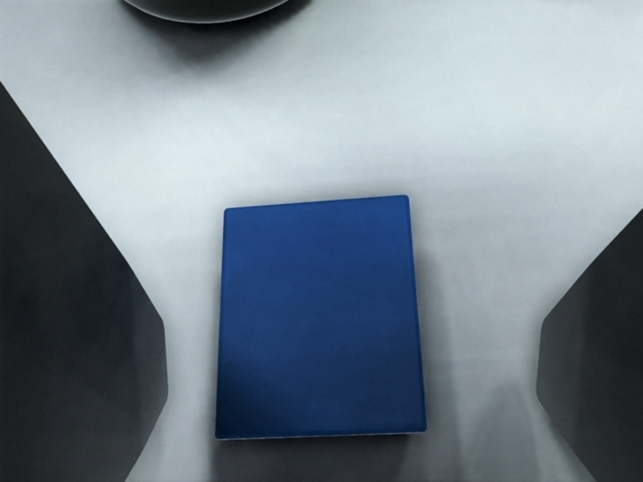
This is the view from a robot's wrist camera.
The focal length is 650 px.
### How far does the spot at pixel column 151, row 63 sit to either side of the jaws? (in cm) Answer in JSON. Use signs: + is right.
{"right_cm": -4.0}

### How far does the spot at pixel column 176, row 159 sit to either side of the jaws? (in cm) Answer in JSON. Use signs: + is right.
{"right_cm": -3.2}

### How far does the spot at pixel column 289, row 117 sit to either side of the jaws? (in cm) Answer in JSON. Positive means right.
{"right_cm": -1.1}

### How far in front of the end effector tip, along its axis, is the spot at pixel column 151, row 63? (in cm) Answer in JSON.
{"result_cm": 5.6}

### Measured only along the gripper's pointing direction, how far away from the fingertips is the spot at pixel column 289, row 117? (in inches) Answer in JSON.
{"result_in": 1.7}

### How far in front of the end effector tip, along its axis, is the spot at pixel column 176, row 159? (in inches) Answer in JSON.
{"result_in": 1.6}

